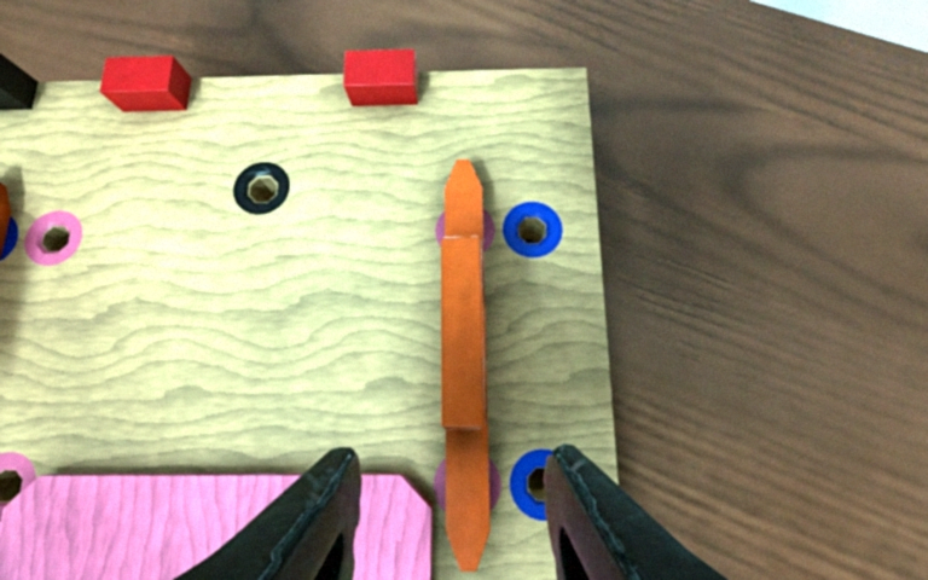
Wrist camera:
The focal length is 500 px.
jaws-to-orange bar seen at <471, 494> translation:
right 0 cm; down 4 cm; forward 3 cm
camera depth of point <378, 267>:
17 cm
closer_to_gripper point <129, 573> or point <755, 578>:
point <129, 573>
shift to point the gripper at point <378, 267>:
left 3 cm; up 1 cm
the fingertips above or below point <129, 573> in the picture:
above
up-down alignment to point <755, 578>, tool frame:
down 13 cm
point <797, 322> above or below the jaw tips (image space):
above
